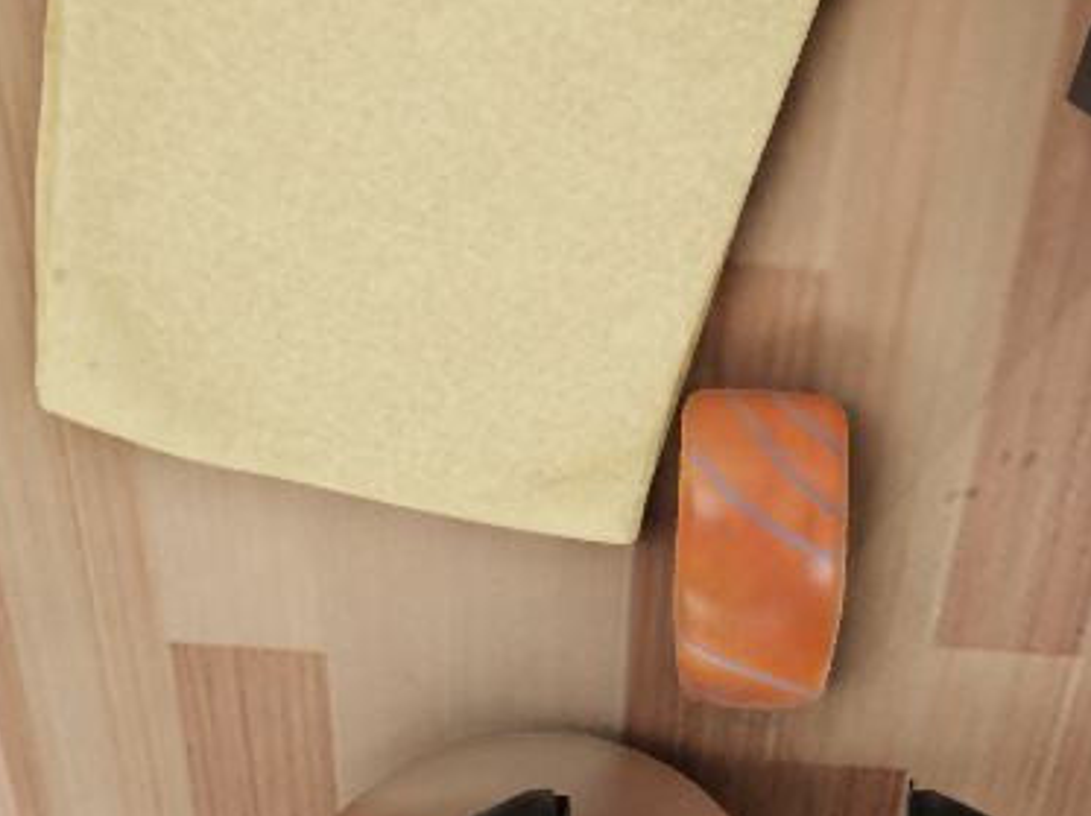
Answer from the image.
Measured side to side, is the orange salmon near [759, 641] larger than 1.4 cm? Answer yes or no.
yes

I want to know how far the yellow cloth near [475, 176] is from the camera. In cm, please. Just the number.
18.4

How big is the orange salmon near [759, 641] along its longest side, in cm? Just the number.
5.7

